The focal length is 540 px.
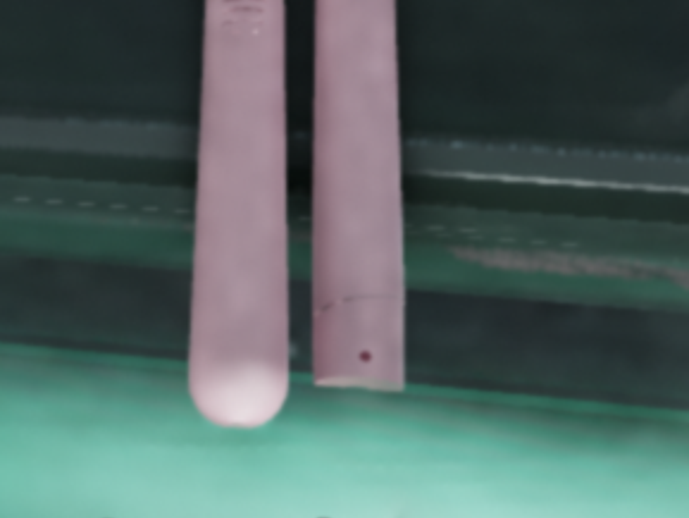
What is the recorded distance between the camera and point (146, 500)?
20.0cm

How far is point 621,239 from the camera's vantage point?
21.2 cm

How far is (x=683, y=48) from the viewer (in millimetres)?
243

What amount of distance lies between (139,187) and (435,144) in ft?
0.326

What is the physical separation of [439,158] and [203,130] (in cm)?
7.8

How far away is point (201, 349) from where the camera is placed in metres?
0.132

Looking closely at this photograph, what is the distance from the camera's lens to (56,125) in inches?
7.03

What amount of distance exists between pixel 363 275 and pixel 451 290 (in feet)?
0.269

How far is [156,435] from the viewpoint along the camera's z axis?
218mm

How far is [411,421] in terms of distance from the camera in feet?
0.819

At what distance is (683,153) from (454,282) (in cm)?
7.5

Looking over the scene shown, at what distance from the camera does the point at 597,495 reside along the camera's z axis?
24.8cm

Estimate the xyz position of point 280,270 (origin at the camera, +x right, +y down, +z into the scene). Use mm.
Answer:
(-20, 4, 151)

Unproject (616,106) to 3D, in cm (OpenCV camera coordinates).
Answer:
(8.2, -4.6, 22.3)

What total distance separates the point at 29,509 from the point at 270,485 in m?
0.103

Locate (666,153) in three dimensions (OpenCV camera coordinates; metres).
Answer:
(0.094, -0.028, 0.215)

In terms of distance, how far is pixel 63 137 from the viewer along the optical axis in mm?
178
